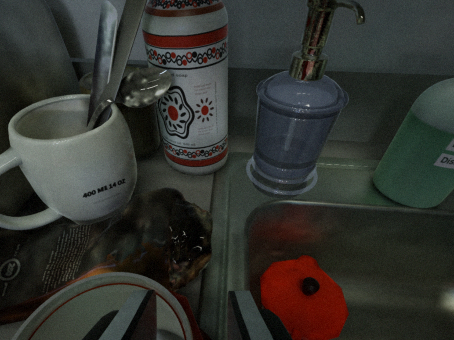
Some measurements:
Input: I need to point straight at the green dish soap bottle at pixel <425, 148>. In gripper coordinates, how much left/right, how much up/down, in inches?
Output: 8.9 right, 3.4 up
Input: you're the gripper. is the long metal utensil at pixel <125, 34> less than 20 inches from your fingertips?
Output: yes
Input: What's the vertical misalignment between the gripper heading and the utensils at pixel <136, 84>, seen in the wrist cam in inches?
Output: 5.6 up
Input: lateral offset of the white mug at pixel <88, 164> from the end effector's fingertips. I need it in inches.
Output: 3.6 left
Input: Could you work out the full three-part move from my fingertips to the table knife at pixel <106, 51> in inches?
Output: 3.2 left, 6.4 up, 5.8 forward
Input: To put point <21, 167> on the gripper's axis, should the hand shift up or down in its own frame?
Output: up
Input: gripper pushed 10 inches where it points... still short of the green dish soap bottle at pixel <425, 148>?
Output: no
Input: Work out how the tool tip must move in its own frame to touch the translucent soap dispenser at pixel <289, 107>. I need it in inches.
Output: 3.1 right, 4.6 up, 6.0 forward
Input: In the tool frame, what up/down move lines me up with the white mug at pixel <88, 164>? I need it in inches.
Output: 2.5 up
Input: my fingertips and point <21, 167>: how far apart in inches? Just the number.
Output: 8.3
